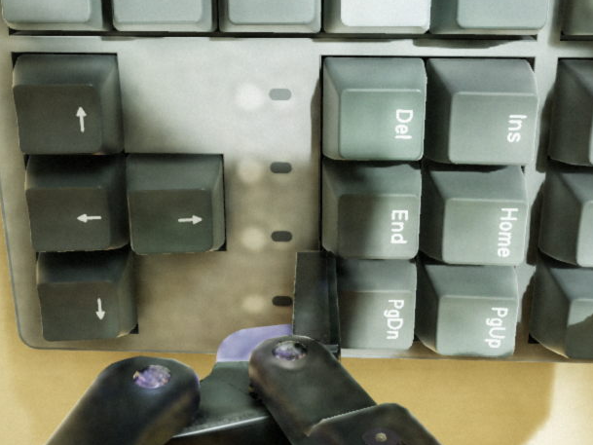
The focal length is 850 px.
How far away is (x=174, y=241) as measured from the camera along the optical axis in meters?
0.16

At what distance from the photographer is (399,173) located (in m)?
0.16

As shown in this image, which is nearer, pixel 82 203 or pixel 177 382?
pixel 177 382

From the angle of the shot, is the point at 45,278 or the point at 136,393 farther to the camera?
the point at 45,278

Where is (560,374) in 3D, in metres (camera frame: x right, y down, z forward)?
(0.064, 0.037, 0.204)

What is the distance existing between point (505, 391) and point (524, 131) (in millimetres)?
84

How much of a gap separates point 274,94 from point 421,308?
0.05 metres

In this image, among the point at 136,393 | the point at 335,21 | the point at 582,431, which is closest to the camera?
the point at 136,393

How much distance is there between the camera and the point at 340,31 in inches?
5.81

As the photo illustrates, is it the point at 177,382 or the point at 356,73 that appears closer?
the point at 177,382

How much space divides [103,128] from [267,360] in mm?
60

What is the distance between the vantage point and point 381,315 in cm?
16.1

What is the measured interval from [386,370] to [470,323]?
49 millimetres

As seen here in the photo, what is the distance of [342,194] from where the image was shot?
5.99 inches

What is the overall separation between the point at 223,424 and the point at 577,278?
0.08m

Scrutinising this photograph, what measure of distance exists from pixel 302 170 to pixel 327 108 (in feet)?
0.05

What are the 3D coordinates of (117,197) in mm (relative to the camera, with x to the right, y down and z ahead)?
(-34, -5, 162)

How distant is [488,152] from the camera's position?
14.6 cm

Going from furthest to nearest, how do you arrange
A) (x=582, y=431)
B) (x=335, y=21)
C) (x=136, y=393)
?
(x=582, y=431)
(x=335, y=21)
(x=136, y=393)

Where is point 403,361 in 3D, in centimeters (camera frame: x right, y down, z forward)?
(2.6, 3.3, 20.3)

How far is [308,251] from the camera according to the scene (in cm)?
16.1

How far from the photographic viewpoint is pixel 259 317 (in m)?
0.17

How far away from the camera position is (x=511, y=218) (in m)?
0.15
